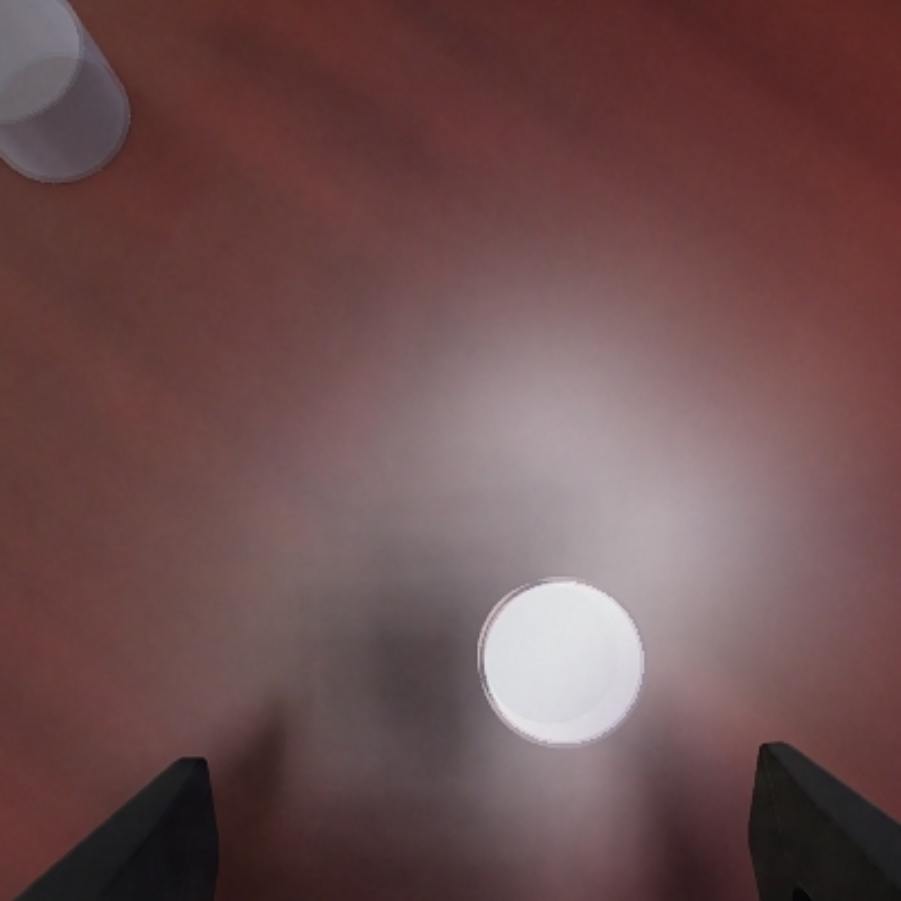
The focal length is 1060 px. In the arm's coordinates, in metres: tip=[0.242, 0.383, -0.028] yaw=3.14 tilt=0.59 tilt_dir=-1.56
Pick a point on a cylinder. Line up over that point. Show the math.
Cylinder: pixel (564, 645)
Spot straight below the gripper: (478, 726)
Gap right in the image: about 0.012 m
Gap up in the image: about 0.014 m
Image right, in the arm's axes = (cos(yaw), sin(yaw)) = (cos(3.14), sin(3.14)) = (-1.000, 0.002)
Image up, in the arm's axes = (-sin(yaw), cos(yaw)) = (-0.002, -1.000)
Move = gap right * image right + gap up * image up = 0.012 * (-1.000, 0.002) + 0.014 * (-0.002, -1.000) = (-0.012, -0.014) m
Target = tip + move = (0.242, 0.383) + (-0.012, -0.014) = (0.230, 0.369) m
Length of the move = sqrt((-0.012)^2 + (-0.014)^2) = 0.018 m
Lined up to begin with (within 0.02 m)? 0.018 < 0.02, so yes
